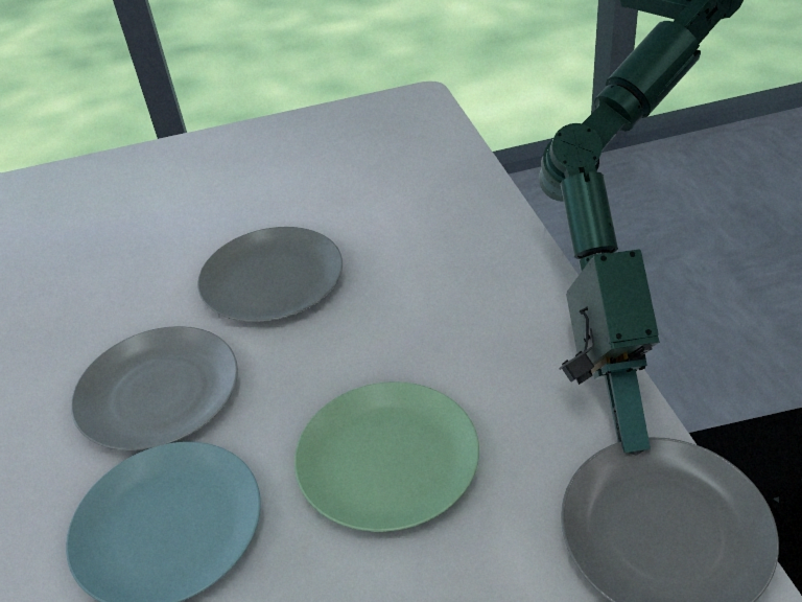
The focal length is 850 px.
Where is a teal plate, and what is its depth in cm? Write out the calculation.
Pixel: (169, 493)
Edges: (71, 522), (257, 522)
Span in the image = 257 - 71 = 186 px
True span ≈ 18.2 cm
Distance from the camera = focal length · true span / span in the image = 850 · 18.2 / 186 = 83.2 cm
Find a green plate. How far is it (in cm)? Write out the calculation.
Pixel: (370, 444)
Edges: (294, 456), (479, 456)
Span in the image = 479 - 294 = 185 px
True span ≈ 18.3 cm
Distance from the camera = focal length · true span / span in the image = 850 · 18.3 / 185 = 84.1 cm
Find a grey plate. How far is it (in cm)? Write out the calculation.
Pixel: (709, 542)
Edges: (561, 519), (773, 519)
Span in the image = 773 - 561 = 212 px
True span ≈ 18.3 cm
Distance from the camera = focal length · true span / span in the image = 850 · 18.3 / 212 = 73.4 cm
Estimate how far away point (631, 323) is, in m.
0.76
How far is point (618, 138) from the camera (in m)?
2.56
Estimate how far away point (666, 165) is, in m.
2.52
